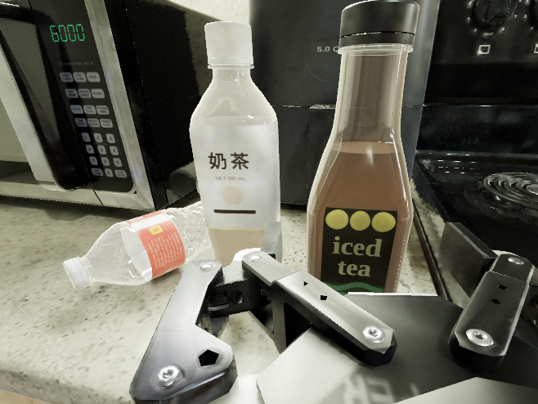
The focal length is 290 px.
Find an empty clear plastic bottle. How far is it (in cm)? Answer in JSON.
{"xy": [132, 251], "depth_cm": 25.9}
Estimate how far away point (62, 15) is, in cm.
30.1
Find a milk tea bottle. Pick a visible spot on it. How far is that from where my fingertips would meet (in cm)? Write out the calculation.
Where the fingertips would meet: pixel (357, 226), depth ~ 16.9 cm
Milk tea bottle: pixel (248, 192), depth ~ 21.0 cm
Ahead = object depth - fingertip depth = 21.0 - 16.9 = 4.1 cm
Right of the fingertips ~ -7.1 cm
Down from the fingertips ~ -2.6 cm
Straight-line distance = sqrt(ahead**2 + right**2 + down**2) = sqrt(4.1**2 + (-7.1)**2 + (-2.6)**2) = 8.6 cm
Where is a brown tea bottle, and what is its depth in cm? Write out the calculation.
Position in the image: (356, 206)
Edges: (317, 170), (406, 170)
Apparent size = 406 - 317 = 89 px
Real size ~ 5.1 cm
Depth = focal length * real size / apparent size = 290 * 5.1 / 89 = 16.6 cm
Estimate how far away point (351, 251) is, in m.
0.18
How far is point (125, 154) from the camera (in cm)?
36.1
